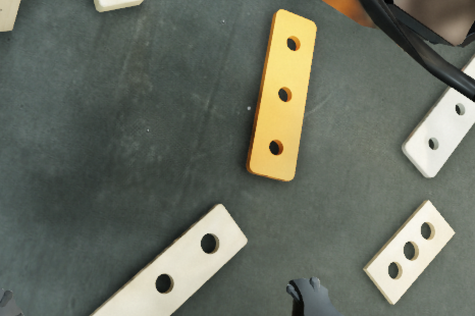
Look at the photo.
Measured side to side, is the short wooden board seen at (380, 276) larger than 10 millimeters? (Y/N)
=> Y
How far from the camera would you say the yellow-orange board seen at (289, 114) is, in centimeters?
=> 38.3 centimeters
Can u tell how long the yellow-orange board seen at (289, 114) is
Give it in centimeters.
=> 11.1 centimeters
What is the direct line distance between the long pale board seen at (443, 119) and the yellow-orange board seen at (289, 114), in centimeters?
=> 12.4 centimeters
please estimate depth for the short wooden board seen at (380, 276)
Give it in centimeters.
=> 38.3 centimeters
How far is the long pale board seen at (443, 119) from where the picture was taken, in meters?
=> 0.422 meters
